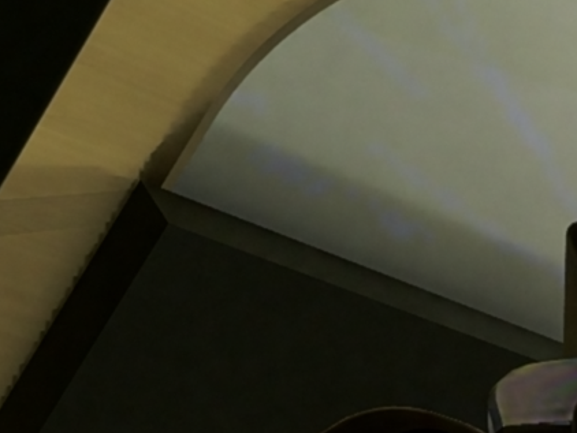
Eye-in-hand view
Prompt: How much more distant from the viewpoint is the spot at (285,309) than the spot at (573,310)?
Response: 367 millimetres

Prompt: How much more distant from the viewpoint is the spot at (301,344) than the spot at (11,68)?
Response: 152 millimetres

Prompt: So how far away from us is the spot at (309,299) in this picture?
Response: 531 millimetres

